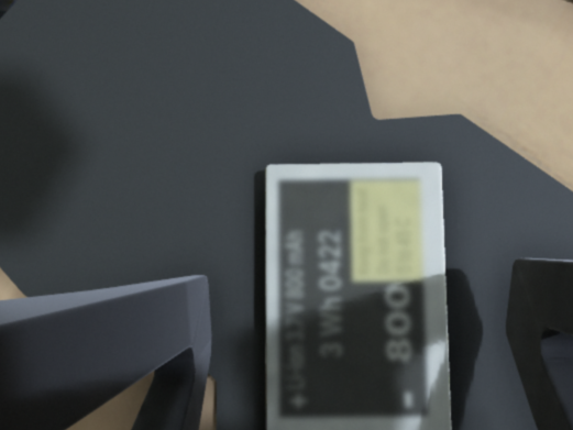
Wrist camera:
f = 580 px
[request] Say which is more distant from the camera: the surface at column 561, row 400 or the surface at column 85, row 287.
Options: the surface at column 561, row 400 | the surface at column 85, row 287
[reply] the surface at column 85, row 287
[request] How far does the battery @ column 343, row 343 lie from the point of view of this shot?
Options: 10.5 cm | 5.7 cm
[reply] 10.5 cm
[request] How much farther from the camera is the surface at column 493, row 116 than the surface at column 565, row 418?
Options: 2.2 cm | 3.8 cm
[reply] 3.8 cm
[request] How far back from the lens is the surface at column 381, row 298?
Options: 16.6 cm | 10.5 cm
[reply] 10.5 cm
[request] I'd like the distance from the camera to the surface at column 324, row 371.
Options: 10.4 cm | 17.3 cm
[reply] 10.4 cm
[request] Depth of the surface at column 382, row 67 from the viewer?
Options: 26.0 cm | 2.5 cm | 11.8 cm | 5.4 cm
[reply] 11.8 cm
